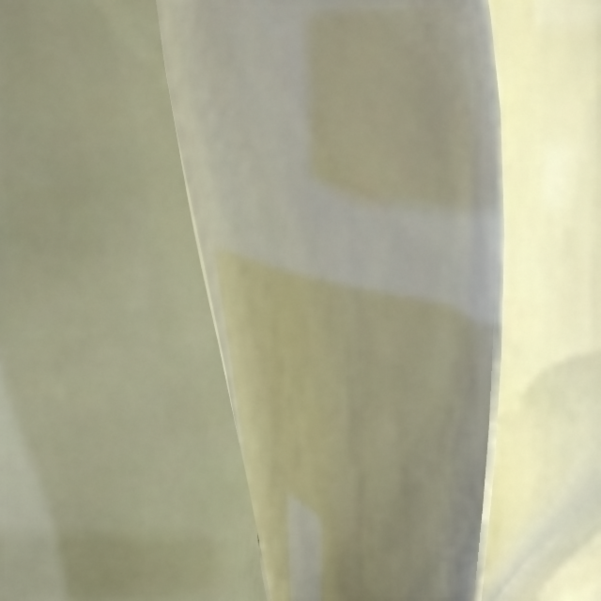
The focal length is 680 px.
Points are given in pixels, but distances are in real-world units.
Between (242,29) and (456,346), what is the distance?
0.217 ft

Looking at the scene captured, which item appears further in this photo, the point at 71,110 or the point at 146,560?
the point at 146,560

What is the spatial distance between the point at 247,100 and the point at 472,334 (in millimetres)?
59

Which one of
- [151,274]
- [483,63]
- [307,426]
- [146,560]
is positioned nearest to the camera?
[483,63]

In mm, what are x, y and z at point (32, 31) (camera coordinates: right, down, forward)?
(-119, -119, 301)

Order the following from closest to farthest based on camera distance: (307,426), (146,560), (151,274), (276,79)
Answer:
(276,79)
(307,426)
(151,274)
(146,560)

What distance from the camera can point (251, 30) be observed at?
0.118 metres

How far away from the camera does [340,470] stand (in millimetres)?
136

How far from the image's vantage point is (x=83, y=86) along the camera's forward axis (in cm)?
30.9

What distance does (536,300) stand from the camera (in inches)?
8.17

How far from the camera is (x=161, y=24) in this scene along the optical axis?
14.8cm

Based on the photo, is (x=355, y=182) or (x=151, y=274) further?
(x=151, y=274)

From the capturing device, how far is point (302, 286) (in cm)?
13.1

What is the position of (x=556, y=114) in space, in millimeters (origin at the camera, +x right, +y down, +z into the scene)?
(73, -53, 194)

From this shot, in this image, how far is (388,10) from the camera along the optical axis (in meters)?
0.101

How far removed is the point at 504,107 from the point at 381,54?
0.111 metres

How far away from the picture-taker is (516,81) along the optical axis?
0.198 metres

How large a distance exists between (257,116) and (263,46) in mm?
12

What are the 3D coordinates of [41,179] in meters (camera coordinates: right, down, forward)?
(-0.120, -0.056, 0.316)

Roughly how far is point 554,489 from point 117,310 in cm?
22.1

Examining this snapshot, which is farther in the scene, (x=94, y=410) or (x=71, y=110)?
(x=94, y=410)

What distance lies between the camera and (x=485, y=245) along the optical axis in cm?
10.2

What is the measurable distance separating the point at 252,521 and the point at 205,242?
0.249 meters
